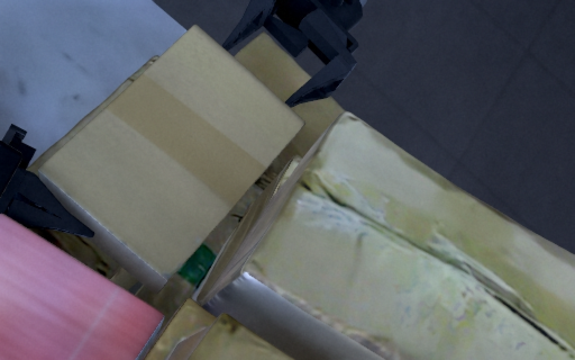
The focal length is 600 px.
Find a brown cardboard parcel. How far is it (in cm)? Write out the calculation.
Location: (194, 119)
Edges: (110, 102), (231, 210)
Size in the image = sqrt((231 - 110)**2 + (210 - 102)**2) = 162 px
Actual size ~ 13.9 cm
Depth = focal length * actual size / size in the image = 600 * 13.9 / 162 = 51.5 cm
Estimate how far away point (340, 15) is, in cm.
63.1
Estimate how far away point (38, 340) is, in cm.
41.8
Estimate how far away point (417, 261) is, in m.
0.348
